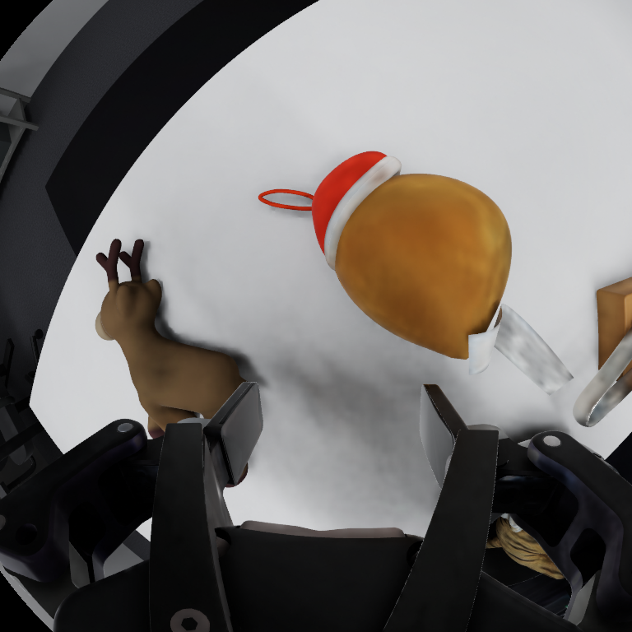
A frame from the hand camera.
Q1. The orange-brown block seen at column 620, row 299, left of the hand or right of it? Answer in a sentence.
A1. For alignment with the orange-brown block seen at column 620, row 299, the direction of travel is right.

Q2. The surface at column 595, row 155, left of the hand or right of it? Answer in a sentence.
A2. For alignment with the surface at column 595, row 155, the direction of travel is right.

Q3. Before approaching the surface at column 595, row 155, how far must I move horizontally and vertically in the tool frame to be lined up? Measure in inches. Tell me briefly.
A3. Go 9.4 inches right and 6.7 inches up.

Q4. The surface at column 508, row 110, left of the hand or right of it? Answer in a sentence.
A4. For alignment with the surface at column 508, row 110, the direction of travel is right.

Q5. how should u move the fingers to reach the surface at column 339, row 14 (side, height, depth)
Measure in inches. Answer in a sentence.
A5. The hand-frame displacement from the fingertips to the surface at column 339, row 14 is 0.3 inches left, 11.4 inches up and 4.6 inches forward.

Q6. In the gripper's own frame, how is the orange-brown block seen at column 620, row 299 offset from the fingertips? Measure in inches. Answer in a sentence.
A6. Move the gripper 9.2 inches right, 1.3 inches up and 3.1 inches forward.

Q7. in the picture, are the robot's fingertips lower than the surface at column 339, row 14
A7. Yes.

